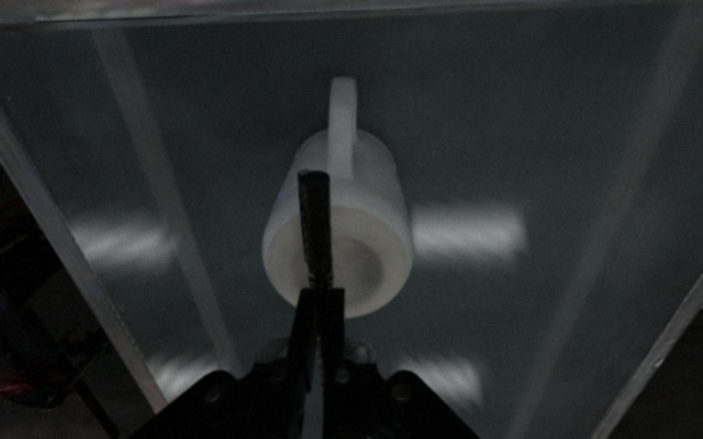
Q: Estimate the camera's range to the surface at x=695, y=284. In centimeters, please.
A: 32.4 centimeters or so.
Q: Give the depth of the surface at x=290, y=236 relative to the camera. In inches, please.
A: It's about 6.0 inches away.
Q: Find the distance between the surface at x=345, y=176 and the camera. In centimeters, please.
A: Somewhere near 16.2 centimeters.
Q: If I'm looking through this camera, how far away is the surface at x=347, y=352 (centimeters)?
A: 11.5 centimeters.
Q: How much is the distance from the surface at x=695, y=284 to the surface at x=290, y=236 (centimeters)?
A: I'd say 42.0 centimeters.
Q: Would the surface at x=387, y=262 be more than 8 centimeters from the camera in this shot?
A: Yes.
